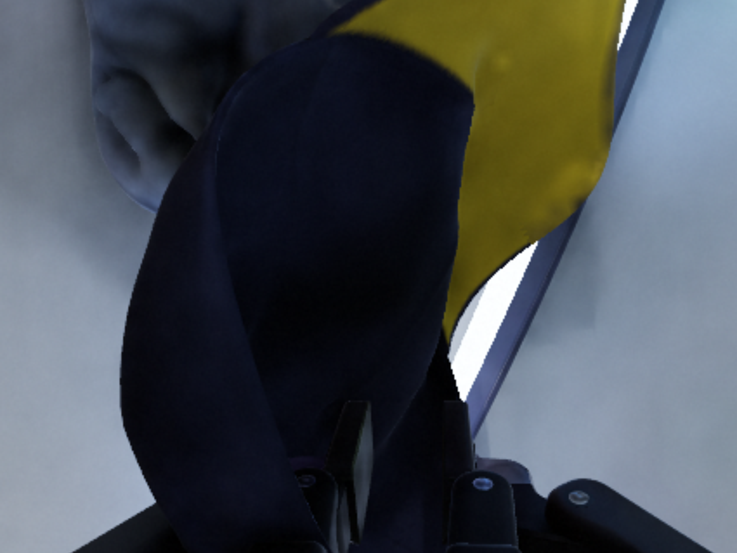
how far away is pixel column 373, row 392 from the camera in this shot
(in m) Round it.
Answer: about 0.16 metres
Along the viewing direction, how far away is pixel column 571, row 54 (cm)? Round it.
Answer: about 15 centimetres
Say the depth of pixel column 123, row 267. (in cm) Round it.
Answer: about 16 centimetres
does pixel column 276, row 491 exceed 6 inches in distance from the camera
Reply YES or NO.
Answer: NO
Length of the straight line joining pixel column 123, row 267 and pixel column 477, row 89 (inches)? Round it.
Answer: about 5 inches
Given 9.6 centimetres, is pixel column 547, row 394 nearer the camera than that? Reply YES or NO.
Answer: NO
